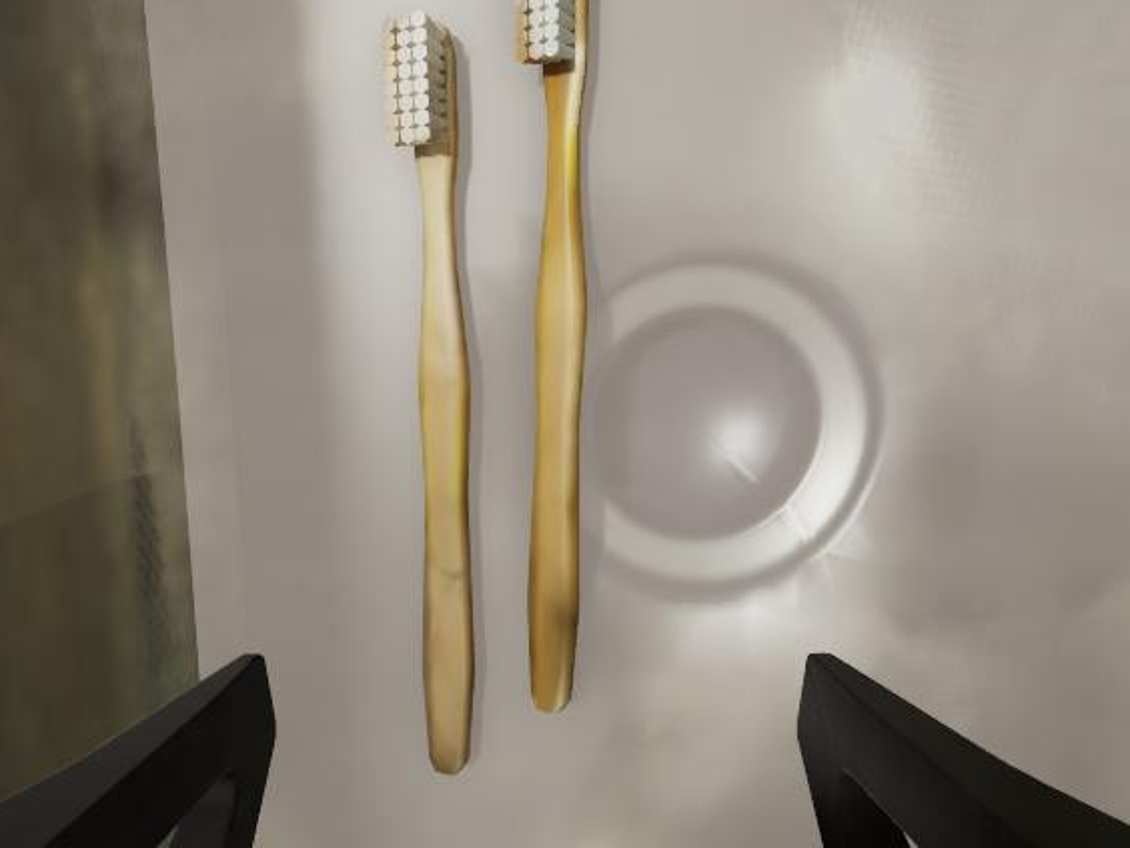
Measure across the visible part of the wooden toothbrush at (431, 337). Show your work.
Real size ≈ 18.6 cm
Edges: (417, 10), (451, 775)
Size in the image = √((451 − 417)² + (775 − 10)²) = 766 px
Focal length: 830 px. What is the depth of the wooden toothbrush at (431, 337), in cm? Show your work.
Depth = focal length × real size / size in the image = 830 × 18.6 / 766 = 20.2 cm
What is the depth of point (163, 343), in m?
0.207
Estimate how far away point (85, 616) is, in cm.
19.1
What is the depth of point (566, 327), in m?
0.199
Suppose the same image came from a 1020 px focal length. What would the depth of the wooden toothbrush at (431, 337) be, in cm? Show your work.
Depth = focal length × real size / size in the image = 1020 × 18.6 / 766 = 24.8 cm
